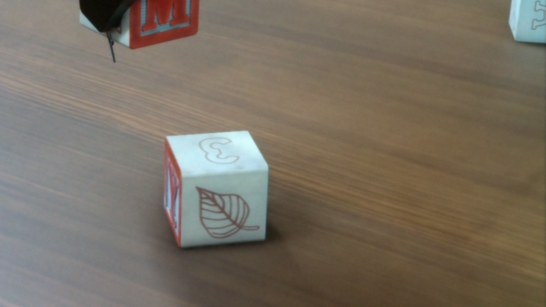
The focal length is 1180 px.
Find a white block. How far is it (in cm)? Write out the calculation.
Position in the image: (218, 195)
Edge pixels: (212, 133), (220, 244)
Size in pixels = √((220 - 212)² + (244 - 133)²) = 111 px
Real size ≈ 4.0 cm
Distance from the camera = focal length · real size / size in pixels = 1180 · 4.0 / 111 = 42.5 cm
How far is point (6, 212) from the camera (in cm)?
42.2
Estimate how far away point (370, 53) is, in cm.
57.4
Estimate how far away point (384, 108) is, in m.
0.513
